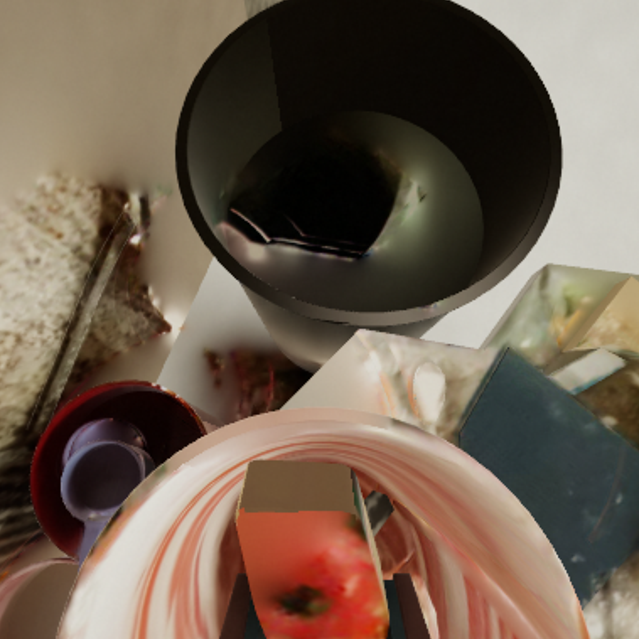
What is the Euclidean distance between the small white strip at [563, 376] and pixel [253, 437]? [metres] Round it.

0.29 m.

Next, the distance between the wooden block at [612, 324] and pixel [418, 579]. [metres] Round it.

0.28 m.

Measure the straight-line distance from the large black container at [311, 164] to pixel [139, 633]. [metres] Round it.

0.73 m.

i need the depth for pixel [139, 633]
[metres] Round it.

0.21 m.

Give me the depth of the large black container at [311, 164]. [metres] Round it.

0.76 m.

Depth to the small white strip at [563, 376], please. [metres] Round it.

0.35 m.

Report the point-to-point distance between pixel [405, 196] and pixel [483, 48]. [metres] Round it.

0.22 m.

